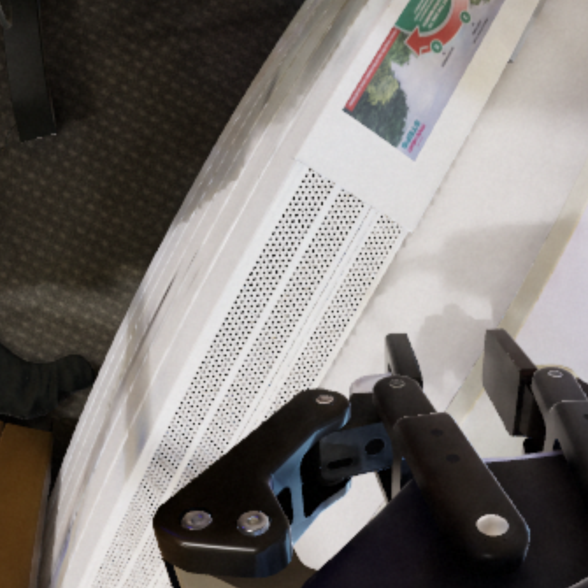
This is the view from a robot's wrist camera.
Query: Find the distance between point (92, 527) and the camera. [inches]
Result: 18.0 inches
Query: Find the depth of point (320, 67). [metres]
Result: 0.426 metres
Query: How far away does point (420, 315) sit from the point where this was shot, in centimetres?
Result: 36.7 centimetres
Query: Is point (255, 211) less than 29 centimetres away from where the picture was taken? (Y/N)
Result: N
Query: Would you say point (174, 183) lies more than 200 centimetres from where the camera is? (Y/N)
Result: N
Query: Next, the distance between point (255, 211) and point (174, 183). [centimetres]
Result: 58.7 centimetres
